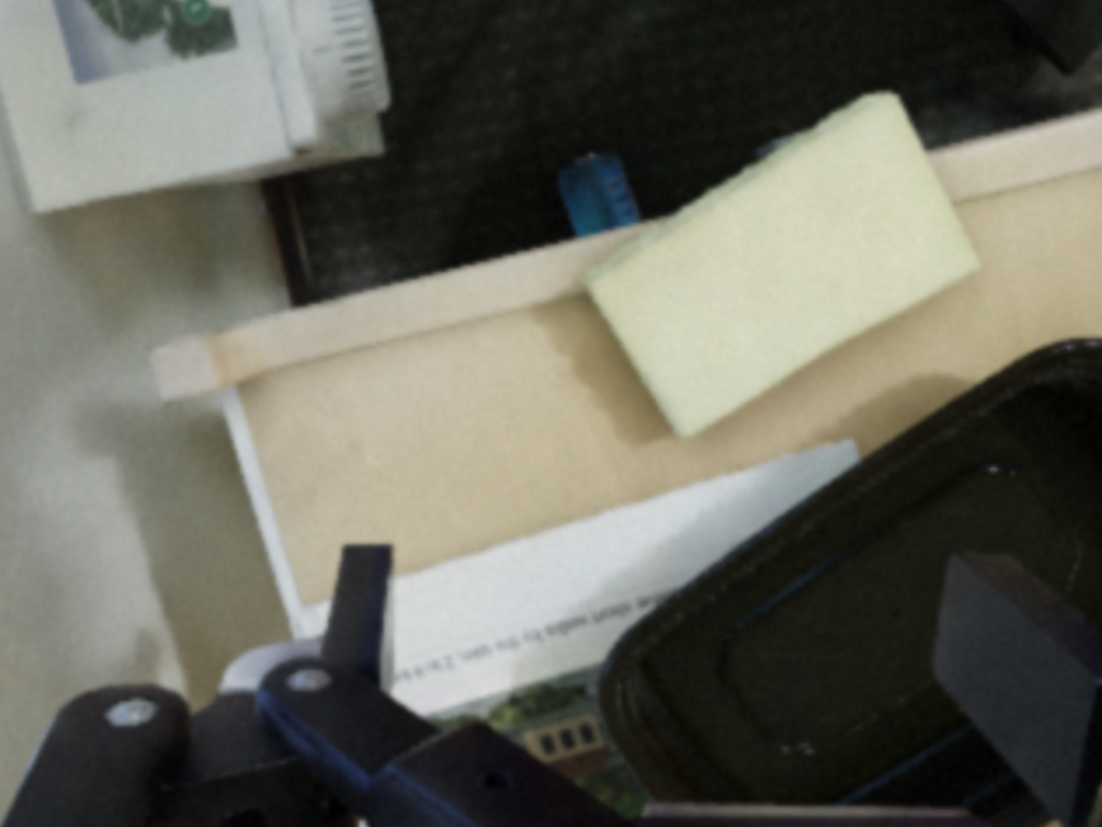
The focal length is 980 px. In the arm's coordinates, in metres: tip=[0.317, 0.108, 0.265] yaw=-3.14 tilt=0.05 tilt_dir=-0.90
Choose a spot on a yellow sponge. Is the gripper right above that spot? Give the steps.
Yellow sponge: at (835, 266)
Going straight down, the gripper lands at: (561, 351)
Offset right in the picture ≈ 0.089 m
Offset up in the picture ≈ 0.035 m
Picture right, in the arm's axes = (cos(yaw), sin(yaw)) = (cos(-3.14), sin(-3.14)) = (-1.000, -0.002)
Picture up, in the arm's axes = (-sin(yaw), cos(yaw)) = (0.002, -1.000)
Move = offset right × picture right + offset up × picture up = 0.089 × (-1.000, -0.002) + 0.035 × (0.002, -1.000) = (-0.089, -0.035) m
Target = tip + move = (0.317, 0.108) + (-0.089, -0.035) = (0.228, 0.073) m
Length of the move = √((-0.089)² + (-0.035)²) = 0.096 m
Lined up (within 0.02 m)? 0.096 ≥ 0.02, so no
